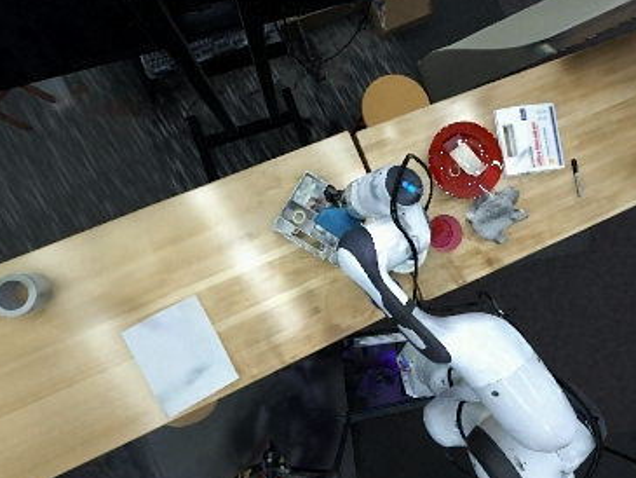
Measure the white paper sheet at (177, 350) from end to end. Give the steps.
Real size ≈ 28.3 cm
Opposite edges: (157, 312), (203, 398)
Apparent size = √((203 − 157)² + (398 − 312)²) = 98 px
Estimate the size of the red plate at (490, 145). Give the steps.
Real size ≈ 25.5 cm
Opposite edges: (438, 132), (492, 187)
Apparent size = √((492 − 438)² + (187 − 132)²) = 77 px
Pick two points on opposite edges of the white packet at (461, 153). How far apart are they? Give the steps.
Real size ≈ 14.5 cm
Opposite edges: (451, 139), (477, 174)
Apparent size = √((477 − 451)² + (174 − 139)²) = 44 px
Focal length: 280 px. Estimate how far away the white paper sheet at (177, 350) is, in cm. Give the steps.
Distance from the camera = focal length × real size / apparent size = 280 × 28.3 / 98 = 80.9 cm
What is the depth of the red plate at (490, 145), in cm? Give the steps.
Distance from the camera = focal length × real size / apparent size = 280 × 25.5 / 77 = 92.7 cm
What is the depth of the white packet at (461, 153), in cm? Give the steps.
Distance from the camera = focal length × real size / apparent size = 280 × 14.5 / 44 = 92.3 cm
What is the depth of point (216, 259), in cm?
83.7
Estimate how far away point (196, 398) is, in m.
0.806
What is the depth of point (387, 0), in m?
1.703
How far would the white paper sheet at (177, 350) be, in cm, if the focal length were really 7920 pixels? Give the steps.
Distance from the camera = focal length × real size / apparent size = 7920 × 28.3 / 98 = 2287.1 cm
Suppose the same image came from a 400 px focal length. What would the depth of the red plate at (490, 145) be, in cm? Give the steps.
Distance from the camera = focal length × real size / apparent size = 400 × 25.5 / 77 = 132.5 cm
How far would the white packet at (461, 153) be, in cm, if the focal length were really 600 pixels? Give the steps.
Distance from the camera = focal length × real size / apparent size = 600 × 14.5 / 44 = 197.7 cm
